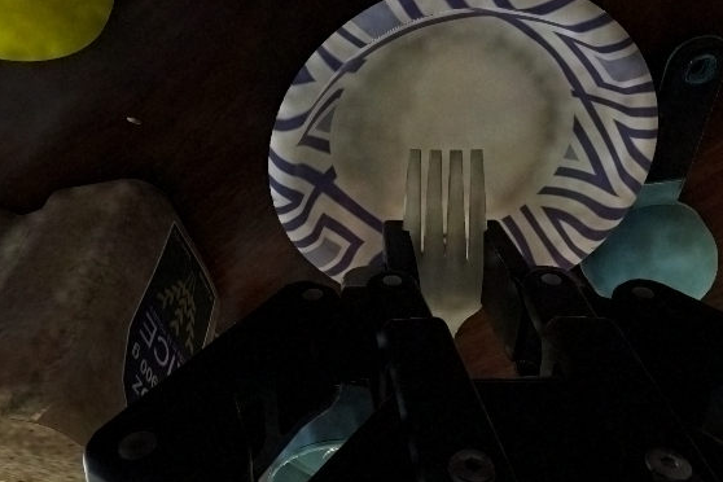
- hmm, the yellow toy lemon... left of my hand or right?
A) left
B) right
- A) left
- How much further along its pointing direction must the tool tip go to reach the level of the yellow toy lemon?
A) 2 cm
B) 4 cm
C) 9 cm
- A) 2 cm
